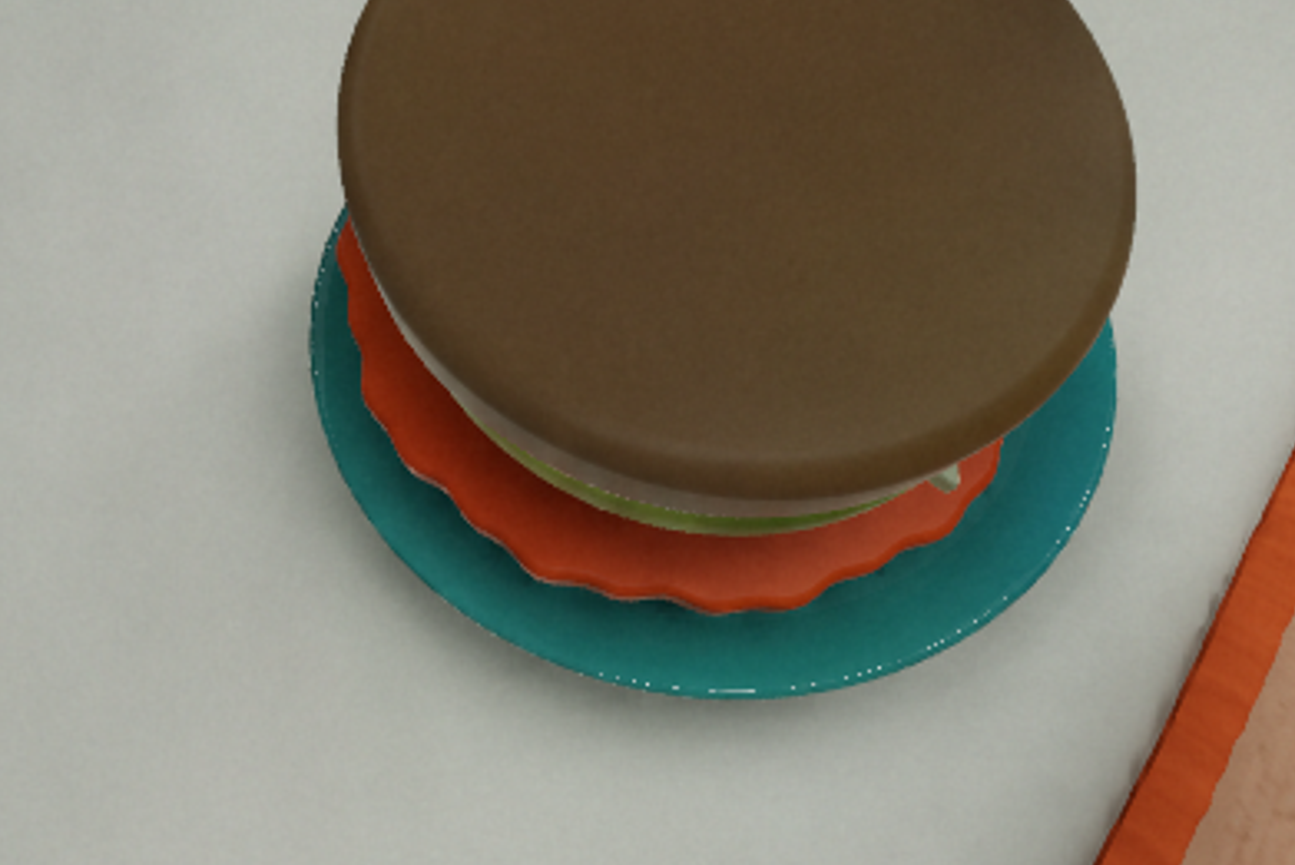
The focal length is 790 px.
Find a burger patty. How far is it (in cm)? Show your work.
Pixel: (680, 74)
Edges: (341, 169), (1135, 169)
Size in pixels = 1135 - 341 = 794 px
Physical size ≈ 6.4 cm
Depth = focal length · physical size / size in pixels = 790 · 6.4 / 794 = 6.4 cm
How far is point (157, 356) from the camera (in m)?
0.107
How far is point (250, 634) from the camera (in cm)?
9.0
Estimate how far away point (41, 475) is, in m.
0.098
